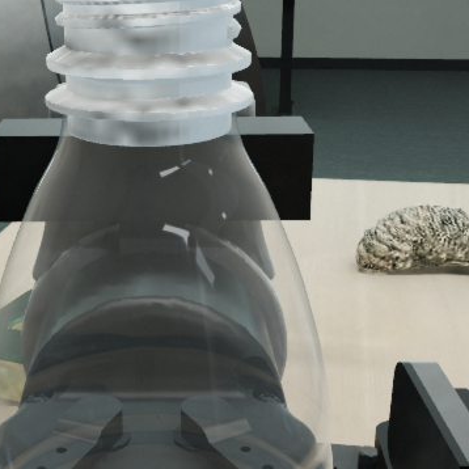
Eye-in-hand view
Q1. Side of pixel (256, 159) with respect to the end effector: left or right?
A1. right

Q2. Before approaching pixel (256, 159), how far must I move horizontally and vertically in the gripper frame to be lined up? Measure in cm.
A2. right: 2.7 centimeters / up: 2.2 centimeters

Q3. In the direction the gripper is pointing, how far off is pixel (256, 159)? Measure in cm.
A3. about 9.0 centimeters

